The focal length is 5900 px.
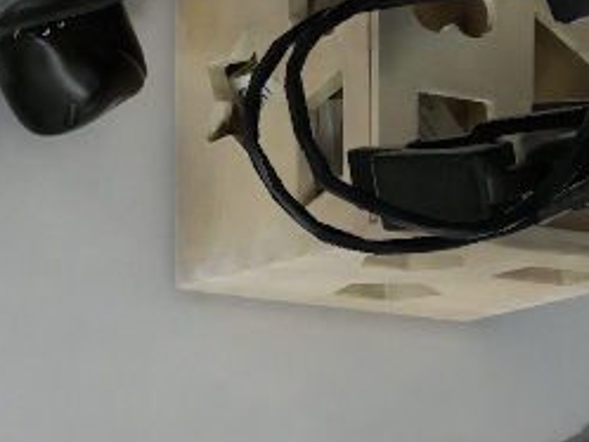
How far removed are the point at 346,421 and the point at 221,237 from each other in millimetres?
106

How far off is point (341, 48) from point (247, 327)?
0.472 ft

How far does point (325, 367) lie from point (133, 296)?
0.302ft

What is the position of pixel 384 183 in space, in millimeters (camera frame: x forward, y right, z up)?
(2048, 31, 13)

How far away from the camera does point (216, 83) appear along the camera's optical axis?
226.0 cm

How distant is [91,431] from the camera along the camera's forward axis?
223.1 cm

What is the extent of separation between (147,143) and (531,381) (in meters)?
0.200

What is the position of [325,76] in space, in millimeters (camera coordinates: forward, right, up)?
(2196, 11, 54)

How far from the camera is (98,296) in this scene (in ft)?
7.355

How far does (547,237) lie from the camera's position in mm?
2191

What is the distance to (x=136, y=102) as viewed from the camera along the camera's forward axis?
2266mm

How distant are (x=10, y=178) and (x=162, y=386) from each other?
10.1cm

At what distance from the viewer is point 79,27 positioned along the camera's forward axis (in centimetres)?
219.4

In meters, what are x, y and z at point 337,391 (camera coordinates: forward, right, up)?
(2.301, 0.017, -0.066)

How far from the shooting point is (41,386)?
2.221 metres

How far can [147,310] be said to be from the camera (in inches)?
88.75

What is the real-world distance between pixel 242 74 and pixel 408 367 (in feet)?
0.472

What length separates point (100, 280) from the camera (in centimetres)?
224.4
